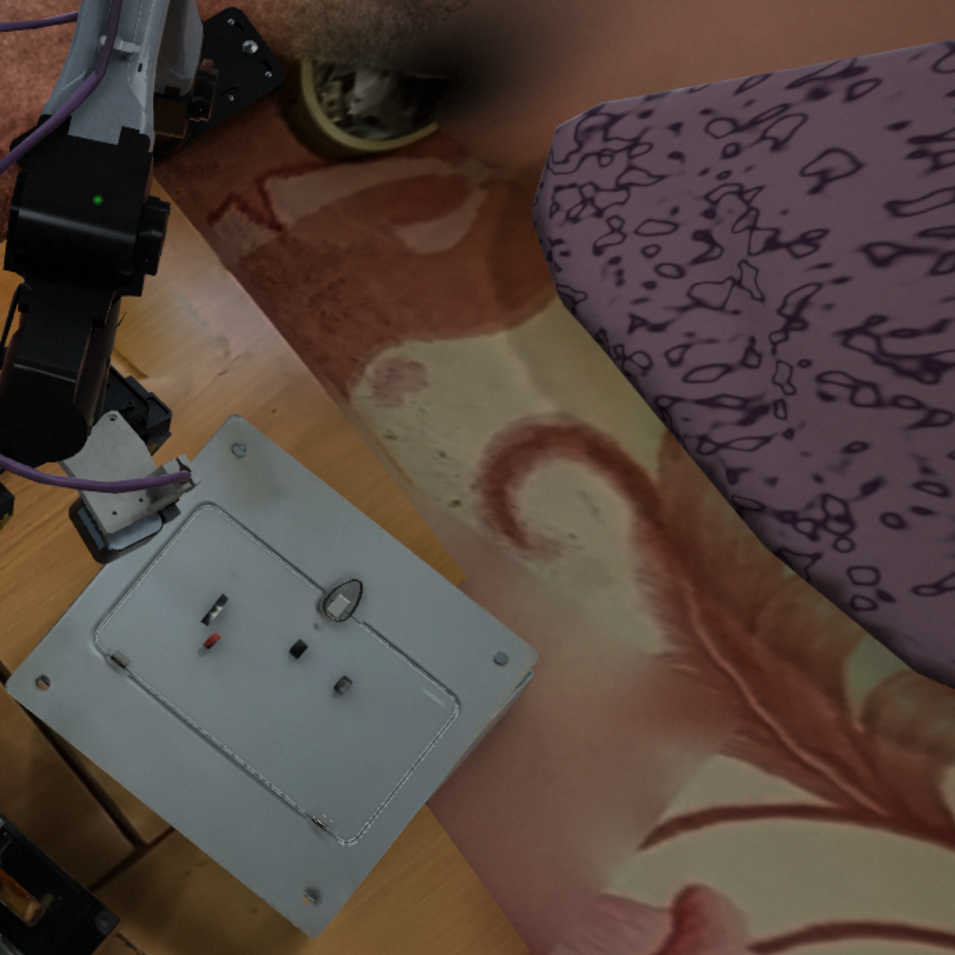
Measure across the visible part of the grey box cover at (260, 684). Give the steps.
Actual span ~ 24.3 cm
Opposite edges: (158, 814), (384, 530)
Apparent span = sqrt((384 - 158)**2 + (814 - 530)**2) = 363 px
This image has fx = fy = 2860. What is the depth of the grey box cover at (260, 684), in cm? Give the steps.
Distance = focal length * actual span / apparent span = 2860 * 24.3 / 363 = 191.5 cm
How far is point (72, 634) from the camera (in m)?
1.89
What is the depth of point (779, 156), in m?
2.00
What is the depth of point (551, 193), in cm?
199.1
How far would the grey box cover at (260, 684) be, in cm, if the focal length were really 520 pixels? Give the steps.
Distance = focal length * actual span / apparent span = 520 * 24.3 / 363 = 34.8 cm
